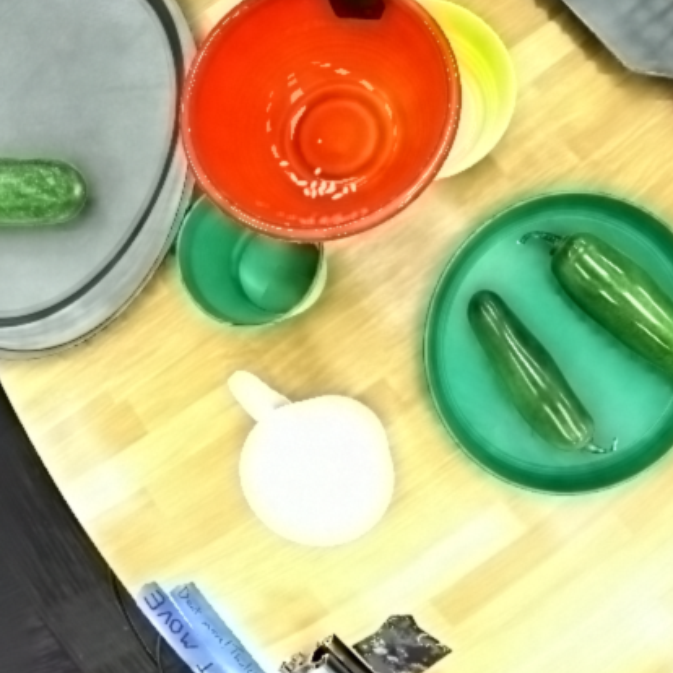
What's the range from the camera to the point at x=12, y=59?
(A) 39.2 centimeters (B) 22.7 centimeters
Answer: (A)
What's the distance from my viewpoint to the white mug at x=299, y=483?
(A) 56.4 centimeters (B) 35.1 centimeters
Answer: (B)
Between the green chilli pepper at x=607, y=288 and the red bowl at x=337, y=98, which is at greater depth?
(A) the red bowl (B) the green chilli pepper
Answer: (B)
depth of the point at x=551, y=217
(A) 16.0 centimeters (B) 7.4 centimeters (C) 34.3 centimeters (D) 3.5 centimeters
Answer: (C)
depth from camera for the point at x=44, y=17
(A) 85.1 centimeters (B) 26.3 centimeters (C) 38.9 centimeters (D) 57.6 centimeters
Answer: (C)
